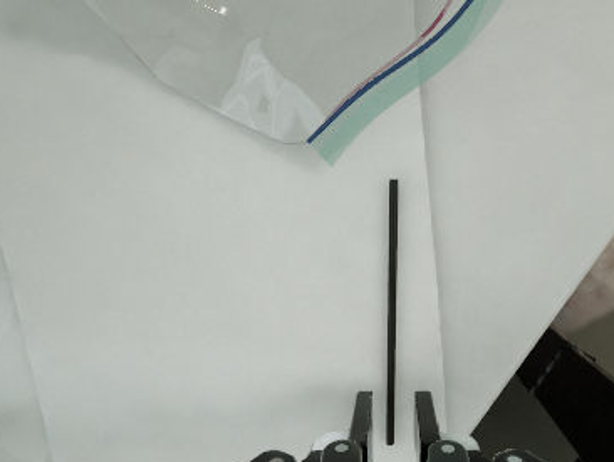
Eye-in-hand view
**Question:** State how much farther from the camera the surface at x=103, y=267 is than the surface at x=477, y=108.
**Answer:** 3.6 centimeters.

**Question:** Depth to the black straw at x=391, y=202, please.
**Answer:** 16.1 centimeters.

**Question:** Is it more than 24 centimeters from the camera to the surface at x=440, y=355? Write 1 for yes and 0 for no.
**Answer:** 0

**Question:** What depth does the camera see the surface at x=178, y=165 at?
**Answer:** 18.1 centimeters.

